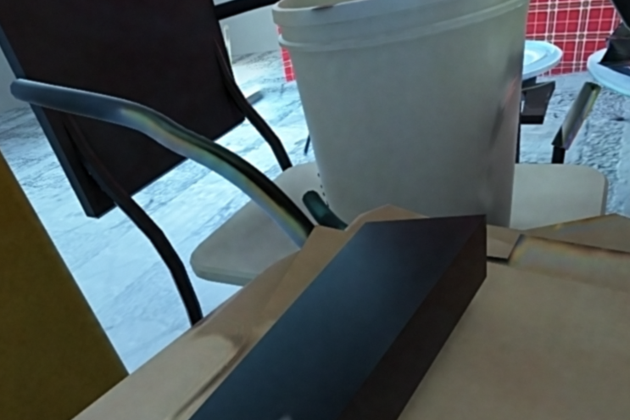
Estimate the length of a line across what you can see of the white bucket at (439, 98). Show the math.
Actual size ≈ 19.7 cm
Edge pixels: (296, 81), (521, 86)
Size in pixels = √((521 − 296)² + (86 − 81)²) = 225 px
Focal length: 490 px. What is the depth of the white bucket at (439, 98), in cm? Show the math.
Distance = focal length × actual size ÷ size in pixels = 490 × 19.7 ÷ 225 = 42.9 cm
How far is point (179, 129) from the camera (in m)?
0.443
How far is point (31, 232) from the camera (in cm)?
43.9
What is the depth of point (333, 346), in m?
0.161
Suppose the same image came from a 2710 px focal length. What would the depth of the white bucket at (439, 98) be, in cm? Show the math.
Distance = focal length × actual size ÷ size in pixels = 2710 × 19.7 ÷ 225 = 237.3 cm
